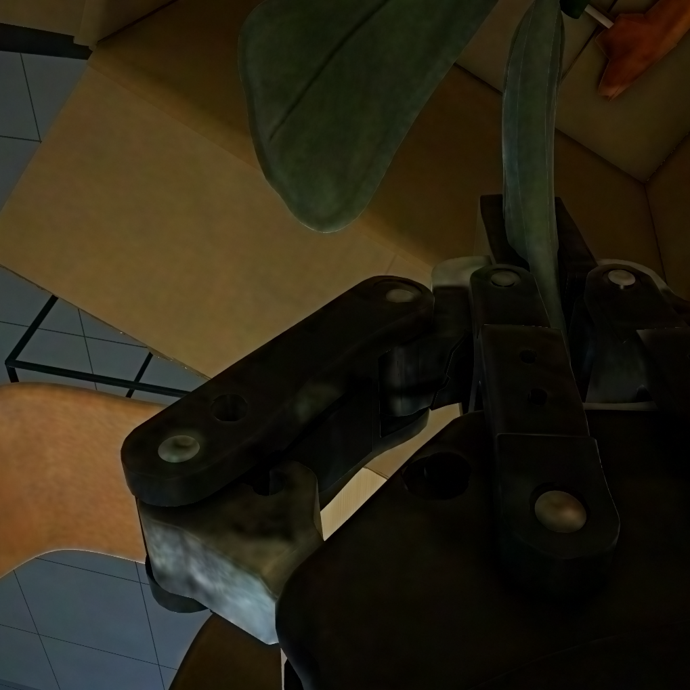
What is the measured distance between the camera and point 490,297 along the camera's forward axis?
12.1 centimetres

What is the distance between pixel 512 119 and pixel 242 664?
65.00 inches

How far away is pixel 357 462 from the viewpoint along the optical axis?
0.120 metres

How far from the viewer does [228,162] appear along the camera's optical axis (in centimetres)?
33.5

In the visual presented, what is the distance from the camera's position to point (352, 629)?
73 millimetres

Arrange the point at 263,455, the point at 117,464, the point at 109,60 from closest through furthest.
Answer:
the point at 263,455
the point at 109,60
the point at 117,464

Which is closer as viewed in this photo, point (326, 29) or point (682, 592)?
point (682, 592)

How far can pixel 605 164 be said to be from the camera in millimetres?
557

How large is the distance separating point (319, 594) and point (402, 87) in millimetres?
120

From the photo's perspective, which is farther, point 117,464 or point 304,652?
point 117,464

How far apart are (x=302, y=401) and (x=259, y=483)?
0.013 metres

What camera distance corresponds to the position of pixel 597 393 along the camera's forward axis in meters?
0.122

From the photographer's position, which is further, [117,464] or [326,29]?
[117,464]

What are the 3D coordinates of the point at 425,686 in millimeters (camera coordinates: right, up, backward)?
(7, -31, -68)

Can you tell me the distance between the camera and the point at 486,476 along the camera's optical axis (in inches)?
3.55

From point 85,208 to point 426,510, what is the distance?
0.285m

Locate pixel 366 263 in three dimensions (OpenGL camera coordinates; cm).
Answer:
(1.0, 3.8, -34.4)

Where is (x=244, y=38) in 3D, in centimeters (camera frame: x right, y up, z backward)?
(-2.6, 7.9, -19.2)

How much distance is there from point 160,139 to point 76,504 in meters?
1.286

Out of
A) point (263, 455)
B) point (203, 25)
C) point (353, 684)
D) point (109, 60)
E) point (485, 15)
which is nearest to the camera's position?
point (353, 684)

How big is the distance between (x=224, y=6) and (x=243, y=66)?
26.0cm

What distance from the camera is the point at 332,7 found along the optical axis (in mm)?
169

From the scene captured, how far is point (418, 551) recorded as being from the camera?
0.081 meters
